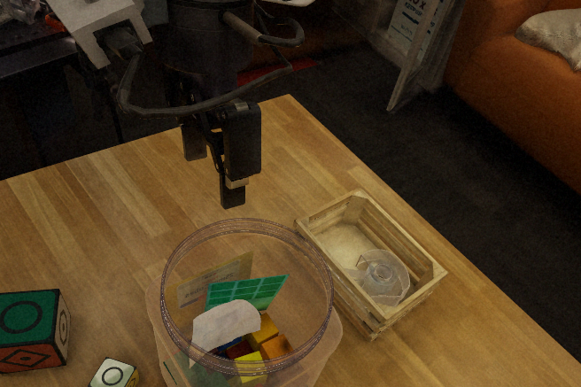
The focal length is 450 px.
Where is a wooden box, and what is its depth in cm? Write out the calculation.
Location: (338, 251)
Endpoints: (320, 207), (411, 310)
Size in pixels = √((411 − 320)² + (310 − 207)²) = 137 px
Physical size ≈ 16.4 cm
Depth = focal length × physical size ÷ size in pixels = 450 × 16.4 ÷ 137 = 53.9 cm
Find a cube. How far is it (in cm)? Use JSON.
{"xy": [116, 376], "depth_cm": 39.9}
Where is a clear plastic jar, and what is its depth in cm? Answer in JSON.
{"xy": [292, 274], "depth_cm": 38.5}
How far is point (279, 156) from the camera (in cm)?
66.6
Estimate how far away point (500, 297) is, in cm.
60.2
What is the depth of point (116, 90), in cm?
76.7
